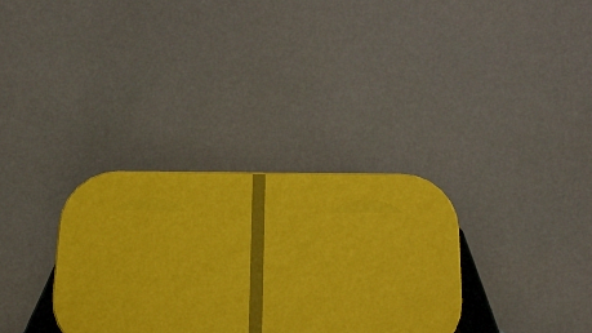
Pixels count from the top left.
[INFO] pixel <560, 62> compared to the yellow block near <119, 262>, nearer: the yellow block near <119, 262>
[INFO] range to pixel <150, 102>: 17.2 centimeters
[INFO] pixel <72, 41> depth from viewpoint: 17.5 centimeters
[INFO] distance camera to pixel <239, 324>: 9.7 centimeters
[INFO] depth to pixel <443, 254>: 10.0 centimeters
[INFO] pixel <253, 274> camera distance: 9.9 centimeters
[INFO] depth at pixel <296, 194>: 10.2 centimeters
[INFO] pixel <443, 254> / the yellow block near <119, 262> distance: 4.6 centimeters
